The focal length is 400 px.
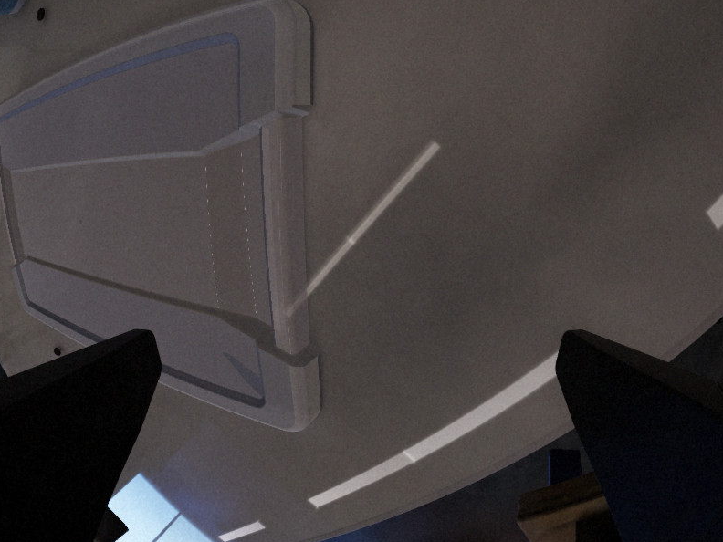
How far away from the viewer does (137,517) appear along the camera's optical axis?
13.56 inches

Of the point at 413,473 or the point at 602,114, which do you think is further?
the point at 413,473

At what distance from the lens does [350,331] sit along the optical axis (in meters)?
0.14

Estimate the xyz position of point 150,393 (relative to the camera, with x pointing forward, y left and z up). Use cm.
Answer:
(7.2, 4.4, -2.6)

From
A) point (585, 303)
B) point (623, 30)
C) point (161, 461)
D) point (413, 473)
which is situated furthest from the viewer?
point (161, 461)

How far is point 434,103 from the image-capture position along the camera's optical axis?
0.11 metres

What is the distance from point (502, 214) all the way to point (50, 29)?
0.859 ft

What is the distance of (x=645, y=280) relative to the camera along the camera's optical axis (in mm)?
100

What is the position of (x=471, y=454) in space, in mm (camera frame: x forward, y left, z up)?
(143, -44, -73)

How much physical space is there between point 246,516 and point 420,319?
20.5cm

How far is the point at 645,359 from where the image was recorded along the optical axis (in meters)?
0.06

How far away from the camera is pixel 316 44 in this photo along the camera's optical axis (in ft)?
0.37

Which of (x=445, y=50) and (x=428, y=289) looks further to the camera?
(x=428, y=289)

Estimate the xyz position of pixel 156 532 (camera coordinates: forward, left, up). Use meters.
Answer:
(0.337, 0.227, -0.292)

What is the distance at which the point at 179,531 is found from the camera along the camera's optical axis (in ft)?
0.99

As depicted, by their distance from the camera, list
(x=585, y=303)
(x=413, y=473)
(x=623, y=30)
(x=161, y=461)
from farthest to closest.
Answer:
(x=161, y=461), (x=413, y=473), (x=585, y=303), (x=623, y=30)

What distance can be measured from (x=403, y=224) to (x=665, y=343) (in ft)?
0.32

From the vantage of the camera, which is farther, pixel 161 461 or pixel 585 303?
pixel 161 461

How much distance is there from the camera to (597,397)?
61 mm

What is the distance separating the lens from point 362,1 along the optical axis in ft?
0.34

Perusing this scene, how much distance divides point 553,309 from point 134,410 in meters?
0.12

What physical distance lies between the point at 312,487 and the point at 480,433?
0.328 ft

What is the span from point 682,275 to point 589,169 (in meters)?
0.04
